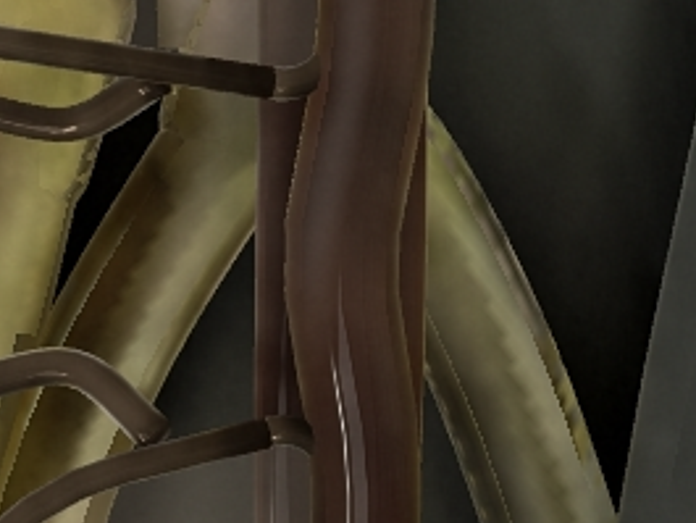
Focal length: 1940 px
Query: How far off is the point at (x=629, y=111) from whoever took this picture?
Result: 14.1 centimetres.
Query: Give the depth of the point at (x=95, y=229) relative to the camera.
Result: 13.8 centimetres.
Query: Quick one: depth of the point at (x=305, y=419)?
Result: 10.9 centimetres.
